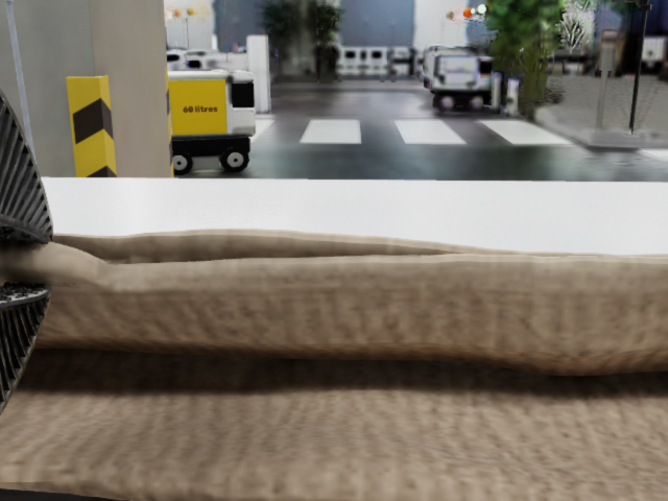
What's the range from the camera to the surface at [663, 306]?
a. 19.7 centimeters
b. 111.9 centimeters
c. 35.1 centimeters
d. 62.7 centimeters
a. 19.7 centimeters
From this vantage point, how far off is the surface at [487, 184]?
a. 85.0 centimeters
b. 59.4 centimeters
b. 59.4 centimeters
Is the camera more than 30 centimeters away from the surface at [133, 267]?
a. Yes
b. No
b. No
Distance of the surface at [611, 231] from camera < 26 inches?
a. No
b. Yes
b. Yes
